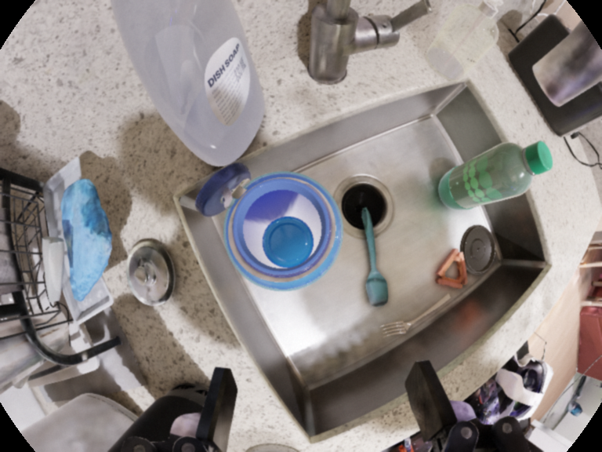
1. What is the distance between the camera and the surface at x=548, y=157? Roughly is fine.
7 inches
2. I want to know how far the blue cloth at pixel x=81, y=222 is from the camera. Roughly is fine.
7 inches
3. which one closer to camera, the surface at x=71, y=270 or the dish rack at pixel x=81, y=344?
the surface at x=71, y=270
